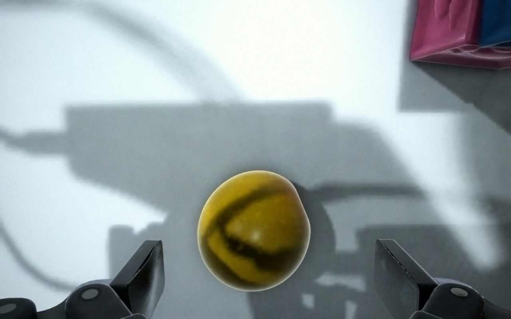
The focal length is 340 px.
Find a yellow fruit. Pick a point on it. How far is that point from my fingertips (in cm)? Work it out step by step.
Where the fingertips would meet: at (268, 247), depth ≈ 15.1 cm
Yellow fruit: at (243, 245), depth ≈ 15.2 cm
Forward = object depth - fingertip depth = 15.2 - 15.1 = 0.1 cm
Right of the fingertips ≈ -1.1 cm
Down from the fingertips ≈ 0.0 cm
Straight-line distance = √(forward² + right² + down²) = √(0.1² + (-1.1)² + 0.0²) = 1.1 cm
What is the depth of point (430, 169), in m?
0.20
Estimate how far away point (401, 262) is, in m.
0.12
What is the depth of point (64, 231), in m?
0.21
